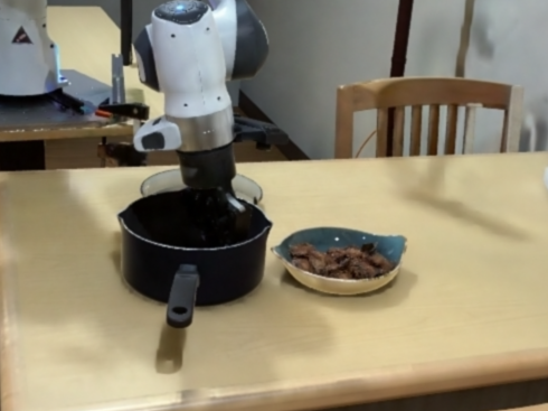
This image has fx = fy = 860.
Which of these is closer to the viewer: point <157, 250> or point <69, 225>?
point <157, 250>
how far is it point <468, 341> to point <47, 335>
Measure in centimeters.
54.1
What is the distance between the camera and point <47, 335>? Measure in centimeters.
107.2
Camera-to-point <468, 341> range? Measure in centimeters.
112.6
